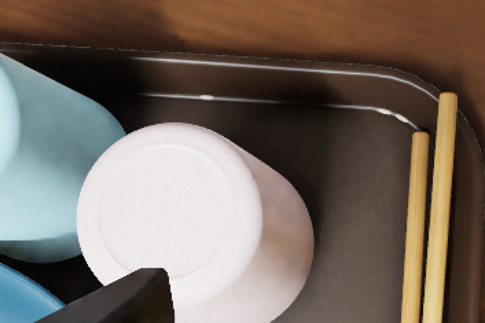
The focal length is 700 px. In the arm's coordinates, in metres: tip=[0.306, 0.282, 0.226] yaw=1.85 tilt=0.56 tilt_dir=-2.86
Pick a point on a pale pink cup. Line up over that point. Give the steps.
Pale pink cup: at (216, 267)
Spot straight below the gripper: (398, 313)
Offset right in the picture ≈ -0.055 m
Offset up in the picture ≈ 0.014 m
Picture right, in the arm's axes = (cos(yaw), sin(yaw)) = (cos(1.85), sin(1.85)) = (-0.276, 0.961)
Picture up, in the arm's axes = (-sin(yaw), cos(yaw)) = (-0.961, -0.276)
Move = offset right × picture right + offset up × picture up = -0.055 × (-0.276, 0.961) + 0.014 × (-0.961, -0.276) = (0.002, -0.057) m
Goal = tip + move = (0.306, 0.282) + (0.002, -0.057) = (0.308, 0.225) m
Distance to move = √(0.002² + (-0.057)²) = 0.057 m
Already lined up (within 0.02 m)? 0.057 ≥ 0.02, so no
